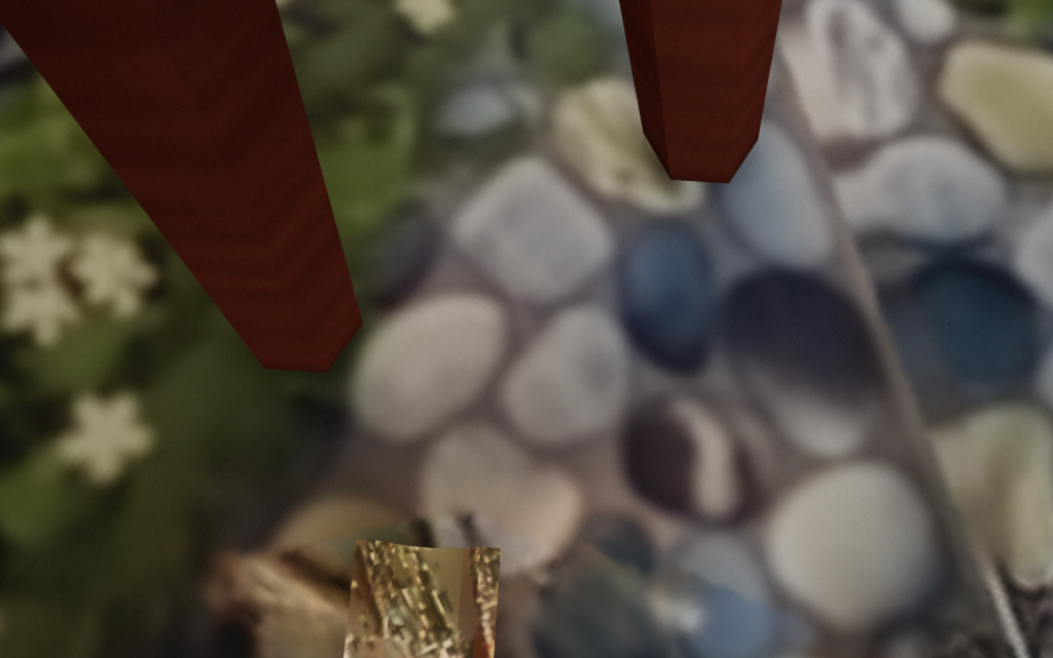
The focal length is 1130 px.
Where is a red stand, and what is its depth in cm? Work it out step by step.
Position in the image: (248, 225)
Edge pixels: (139, 204), (298, 84)
Size in pixels = √((298 - 139)² + (204 - 84)²) = 199 px
Actual size ≈ 4.1 cm
Depth = focal length × actual size / size in pixels = 1130 × 4.1 / 199 = 23.3 cm
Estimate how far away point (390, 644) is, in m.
0.279
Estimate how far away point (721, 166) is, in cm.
32.0
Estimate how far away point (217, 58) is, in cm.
19.3
